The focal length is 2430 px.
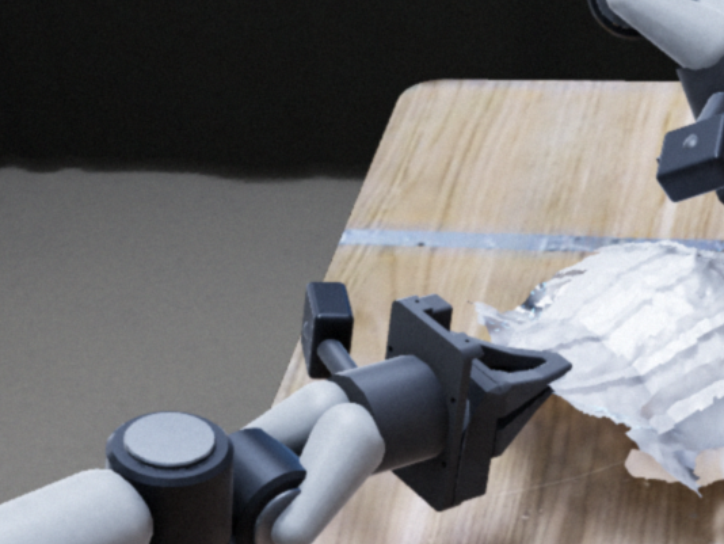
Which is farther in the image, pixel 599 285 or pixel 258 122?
pixel 258 122

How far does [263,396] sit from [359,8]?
558 millimetres

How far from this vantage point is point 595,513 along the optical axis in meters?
1.384

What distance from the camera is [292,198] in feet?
10.916

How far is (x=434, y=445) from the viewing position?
4.202ft

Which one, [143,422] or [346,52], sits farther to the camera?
[346,52]

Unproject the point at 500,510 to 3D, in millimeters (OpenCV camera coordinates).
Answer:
(80, 137, 1396)

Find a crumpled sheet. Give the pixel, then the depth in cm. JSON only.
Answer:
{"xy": [663, 324], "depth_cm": 138.4}

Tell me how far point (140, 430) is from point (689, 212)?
0.552m

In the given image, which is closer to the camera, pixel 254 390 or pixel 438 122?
pixel 438 122

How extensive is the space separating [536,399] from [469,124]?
479mm

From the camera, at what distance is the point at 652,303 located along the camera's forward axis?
139.6 cm

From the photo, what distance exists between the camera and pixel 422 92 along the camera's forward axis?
181.5cm

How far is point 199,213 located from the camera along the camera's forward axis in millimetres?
3323

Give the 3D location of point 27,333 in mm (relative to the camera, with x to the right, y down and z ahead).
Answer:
(-431, 79, 3126)

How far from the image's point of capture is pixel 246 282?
3.165 m

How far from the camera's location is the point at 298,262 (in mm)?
3191

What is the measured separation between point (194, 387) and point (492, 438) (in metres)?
1.710
